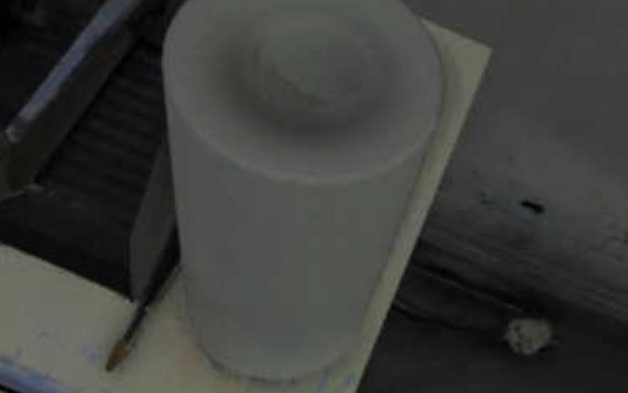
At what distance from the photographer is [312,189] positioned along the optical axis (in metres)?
0.279

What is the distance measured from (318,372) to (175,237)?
11.1 cm

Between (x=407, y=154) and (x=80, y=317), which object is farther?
(x=80, y=317)

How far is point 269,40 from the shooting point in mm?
312

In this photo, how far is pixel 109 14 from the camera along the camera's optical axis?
1.799 ft

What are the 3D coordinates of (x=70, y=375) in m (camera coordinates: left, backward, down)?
(0.123, -0.440, 0.092)

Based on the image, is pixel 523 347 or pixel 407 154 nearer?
pixel 407 154

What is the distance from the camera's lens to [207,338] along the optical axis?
1.421 feet

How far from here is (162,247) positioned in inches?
18.79

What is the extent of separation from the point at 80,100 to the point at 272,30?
0.275 m

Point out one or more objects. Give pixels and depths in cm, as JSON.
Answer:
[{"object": "white paper towel roll", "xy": [274, 282], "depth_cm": 34.1}]

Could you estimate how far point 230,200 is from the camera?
29.9 cm

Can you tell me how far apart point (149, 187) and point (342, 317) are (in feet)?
0.620

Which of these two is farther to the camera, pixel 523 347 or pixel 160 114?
pixel 523 347

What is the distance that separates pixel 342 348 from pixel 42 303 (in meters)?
0.158

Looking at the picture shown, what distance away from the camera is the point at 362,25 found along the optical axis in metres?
0.312

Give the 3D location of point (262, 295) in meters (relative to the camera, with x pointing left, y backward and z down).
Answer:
(0.021, -0.354, 0.042)

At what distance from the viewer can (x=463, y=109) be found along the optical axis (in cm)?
55.5
